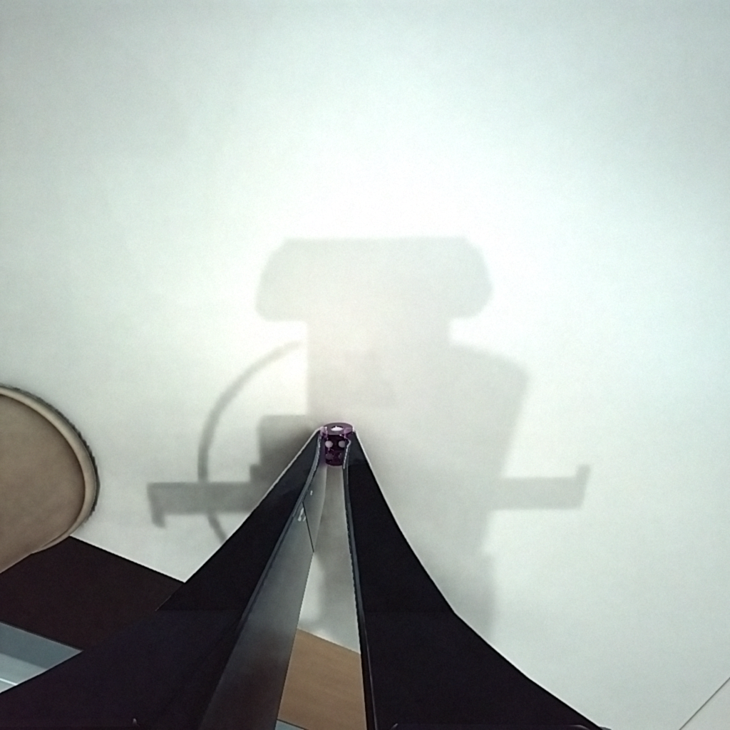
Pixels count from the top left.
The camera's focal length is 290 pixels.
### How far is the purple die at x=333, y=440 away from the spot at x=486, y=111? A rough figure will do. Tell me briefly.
Roughly 5 in in a straight line.

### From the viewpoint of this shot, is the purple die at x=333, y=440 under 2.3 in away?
No

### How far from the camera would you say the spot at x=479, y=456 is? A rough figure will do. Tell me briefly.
Depth: 5 in.

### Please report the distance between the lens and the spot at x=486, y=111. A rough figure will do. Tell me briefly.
The spot at x=486, y=111 sits about 4 in away.

